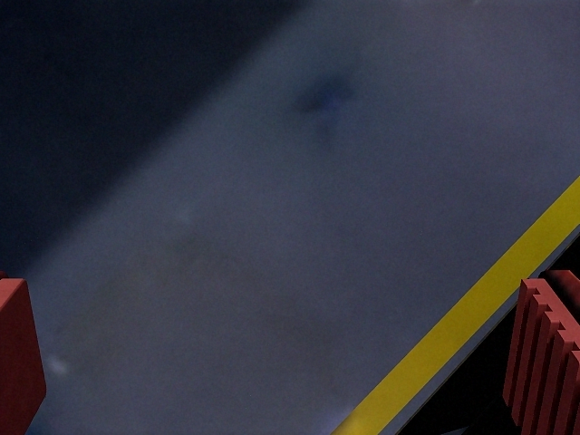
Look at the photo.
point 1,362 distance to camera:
7.8 centimetres
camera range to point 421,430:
75.0 centimetres
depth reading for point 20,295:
8.4 centimetres
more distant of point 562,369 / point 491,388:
point 491,388
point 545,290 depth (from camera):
8.2 centimetres
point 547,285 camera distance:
8.3 centimetres
